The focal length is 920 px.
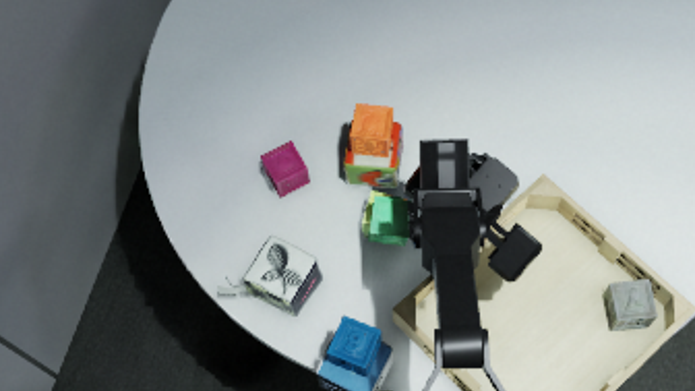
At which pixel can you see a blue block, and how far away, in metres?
(348, 348), 1.158 metres

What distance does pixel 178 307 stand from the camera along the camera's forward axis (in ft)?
6.960

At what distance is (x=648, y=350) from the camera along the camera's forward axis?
1216mm

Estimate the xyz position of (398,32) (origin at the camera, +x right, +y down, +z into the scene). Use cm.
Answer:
(8.3, -26.8, 151.5)

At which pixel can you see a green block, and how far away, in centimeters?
[389,218], 126.4 centimeters

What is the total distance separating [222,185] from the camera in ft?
4.645

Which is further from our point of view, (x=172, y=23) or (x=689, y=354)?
(x=689, y=354)

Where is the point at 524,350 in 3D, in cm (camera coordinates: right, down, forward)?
(24.7, 21.7, 127.4)

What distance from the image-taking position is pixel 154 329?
6.893ft

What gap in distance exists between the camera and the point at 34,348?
1.918m

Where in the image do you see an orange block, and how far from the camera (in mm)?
[365, 129], 1291 mm

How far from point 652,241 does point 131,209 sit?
4.346 feet

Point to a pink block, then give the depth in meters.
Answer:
[292, 166], 1.367 meters

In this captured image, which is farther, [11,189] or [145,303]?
[145,303]

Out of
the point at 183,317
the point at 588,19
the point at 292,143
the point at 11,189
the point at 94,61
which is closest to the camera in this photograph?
the point at 292,143

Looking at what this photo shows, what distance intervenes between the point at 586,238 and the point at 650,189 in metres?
0.130

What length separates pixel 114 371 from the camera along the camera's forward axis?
2064 millimetres

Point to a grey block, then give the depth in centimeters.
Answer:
(619, 298), 124.8 centimeters

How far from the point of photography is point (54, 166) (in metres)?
1.843

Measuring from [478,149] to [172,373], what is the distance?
0.994 metres

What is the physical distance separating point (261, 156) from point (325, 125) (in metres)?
0.133

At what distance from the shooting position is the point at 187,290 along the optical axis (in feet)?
7.014
